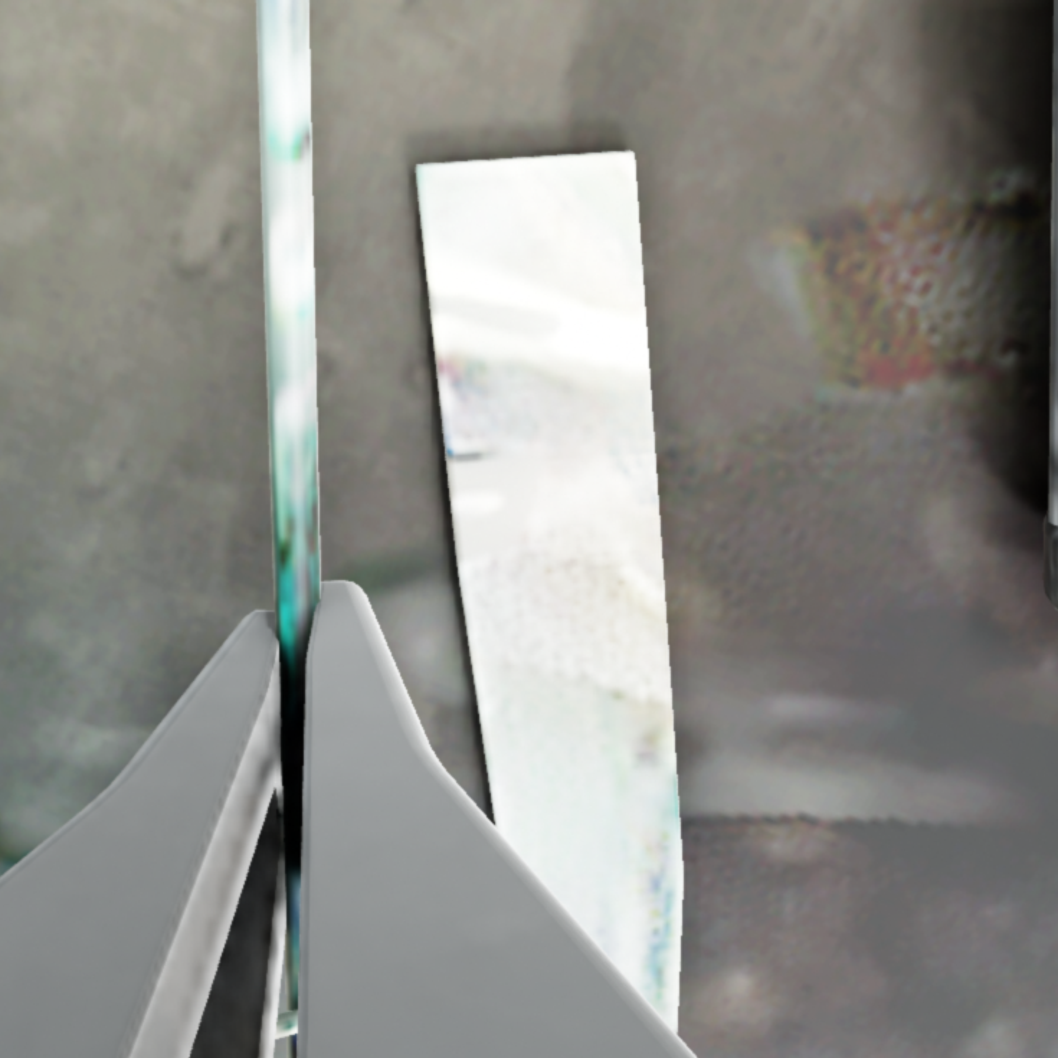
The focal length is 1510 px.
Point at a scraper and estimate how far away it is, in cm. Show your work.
Location: (585, 537)
Endpoints: (463, 604), (664, 590)
Size in pixels = sqrt((664 - 463)**2 + (604 - 590)**2) = 201 px
Actual size ~ 2.2 cm
Distance = focal length * actual size / size in pixels = 1510 * 2.2 / 201 = 16.5 cm
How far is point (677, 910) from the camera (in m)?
0.178
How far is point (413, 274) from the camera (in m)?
0.156
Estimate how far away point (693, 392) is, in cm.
16.1
